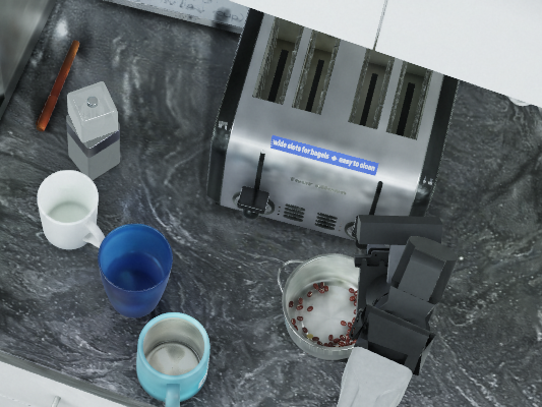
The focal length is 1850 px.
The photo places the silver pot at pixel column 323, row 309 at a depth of 2.20 meters.
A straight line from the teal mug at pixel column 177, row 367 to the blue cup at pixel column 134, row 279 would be 0.12 meters long.
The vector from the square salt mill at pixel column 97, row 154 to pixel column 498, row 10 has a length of 0.66 meters.
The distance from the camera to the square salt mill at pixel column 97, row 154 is 2.23 meters.
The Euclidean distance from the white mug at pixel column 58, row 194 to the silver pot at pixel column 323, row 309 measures 0.35 meters.
